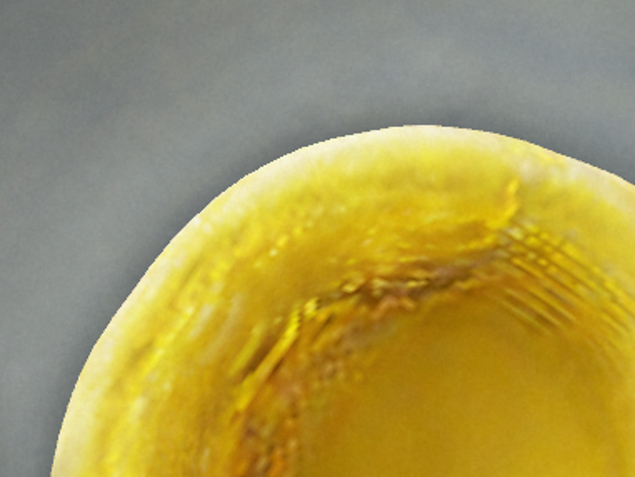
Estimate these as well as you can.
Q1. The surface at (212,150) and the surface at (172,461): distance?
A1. I get 3.3 cm.

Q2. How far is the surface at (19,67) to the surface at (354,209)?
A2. It comes to 4.3 cm.

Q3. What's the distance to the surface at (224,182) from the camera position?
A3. It's roughly 13.3 cm from the lens.

